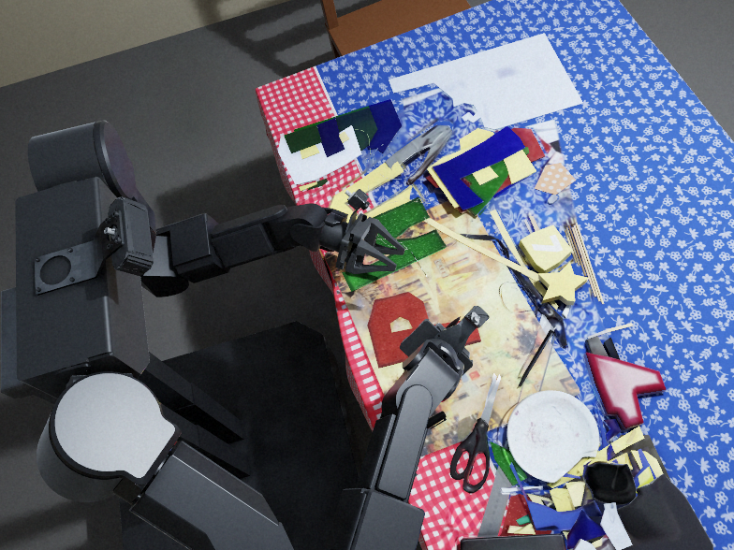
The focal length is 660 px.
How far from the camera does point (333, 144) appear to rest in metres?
1.44

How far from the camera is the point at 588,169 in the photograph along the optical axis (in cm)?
135.1

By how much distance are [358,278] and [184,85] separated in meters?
1.67

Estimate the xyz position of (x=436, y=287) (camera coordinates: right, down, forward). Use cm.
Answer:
(13.5, 2.4, 127.7)

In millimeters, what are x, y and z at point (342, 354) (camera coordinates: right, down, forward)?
(-76, 246, 2032)

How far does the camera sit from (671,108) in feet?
4.56

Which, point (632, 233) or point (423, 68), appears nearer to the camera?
point (632, 233)

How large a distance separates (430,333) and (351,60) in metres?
0.82

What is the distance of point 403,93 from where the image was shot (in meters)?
1.50

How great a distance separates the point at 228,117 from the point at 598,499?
1.96 meters

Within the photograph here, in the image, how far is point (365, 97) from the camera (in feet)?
4.95

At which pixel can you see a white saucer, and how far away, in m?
[535,426], 1.138 m

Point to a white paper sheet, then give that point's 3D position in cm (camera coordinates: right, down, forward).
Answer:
(524, 95), at (34.7, -39.5, 144.9)

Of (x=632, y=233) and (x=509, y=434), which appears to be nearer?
(x=509, y=434)

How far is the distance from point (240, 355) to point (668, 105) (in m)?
1.22

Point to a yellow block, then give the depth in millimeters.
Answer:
(547,242), 1266 millimeters

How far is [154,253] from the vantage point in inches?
48.82

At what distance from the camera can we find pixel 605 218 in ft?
4.26

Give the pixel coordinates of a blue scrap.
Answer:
(543,513)

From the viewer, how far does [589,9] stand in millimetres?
1535
